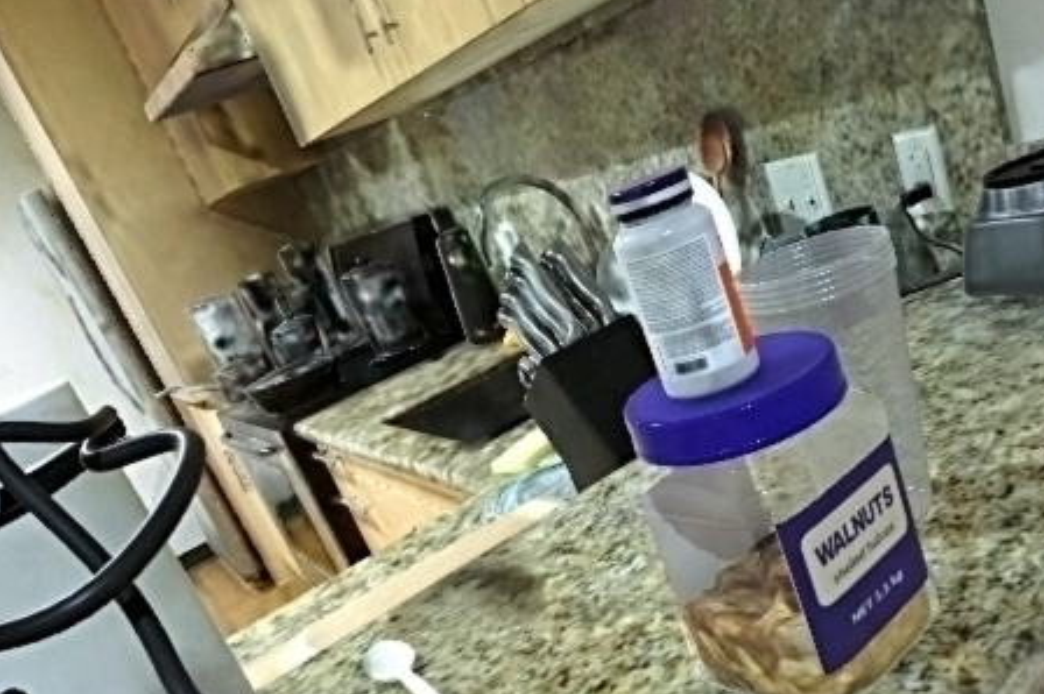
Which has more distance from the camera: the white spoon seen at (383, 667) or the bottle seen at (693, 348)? the white spoon
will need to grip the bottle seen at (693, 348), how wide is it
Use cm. approximately 5.0 cm
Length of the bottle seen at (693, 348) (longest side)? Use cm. approximately 9.1 cm
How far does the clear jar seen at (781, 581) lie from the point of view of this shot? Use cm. approximately 45.2 cm
